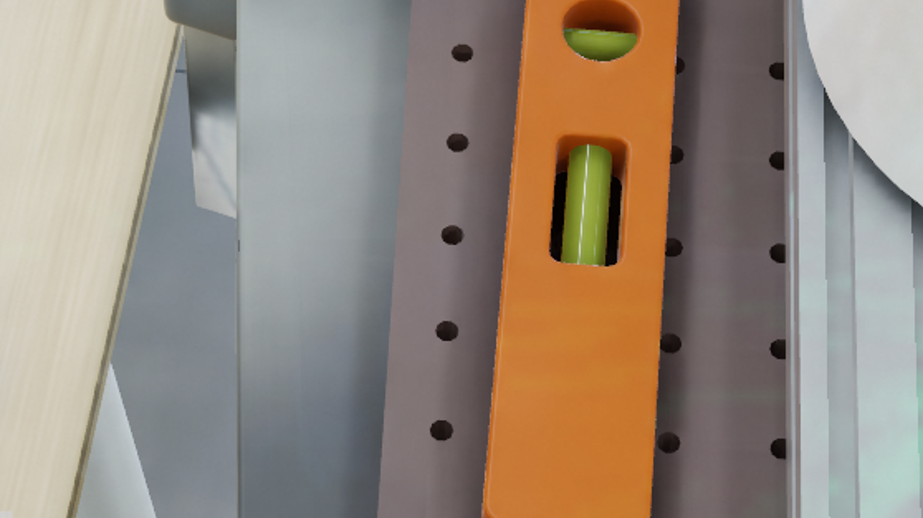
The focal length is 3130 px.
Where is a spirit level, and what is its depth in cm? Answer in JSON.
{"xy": [589, 474], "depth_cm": 67.4}
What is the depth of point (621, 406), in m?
0.683
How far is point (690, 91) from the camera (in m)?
0.747
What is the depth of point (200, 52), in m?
0.880
